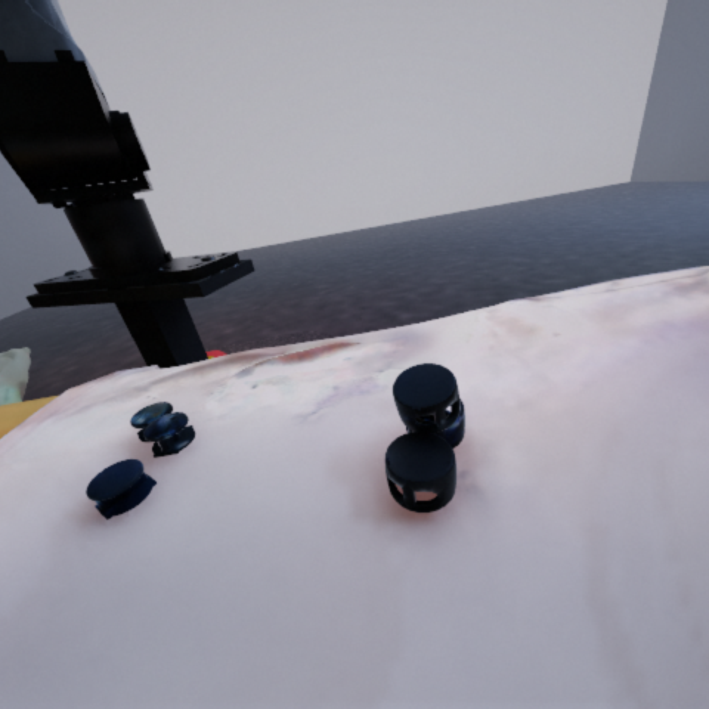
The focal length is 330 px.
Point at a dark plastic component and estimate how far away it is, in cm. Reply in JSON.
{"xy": [127, 480], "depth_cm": 8.6}
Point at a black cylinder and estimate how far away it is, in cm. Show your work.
Location: (414, 386)
Opposite edges: (426, 363), (426, 432)
Span in pixels = 432 - 363 = 69 px
Physical span ≈ 1.8 cm
Depth = focal length * physical span / span in pixels = 330 * 1.8 / 69 = 8.6 cm
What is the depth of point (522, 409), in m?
0.100
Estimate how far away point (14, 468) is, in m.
0.110
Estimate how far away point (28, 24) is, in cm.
23.1
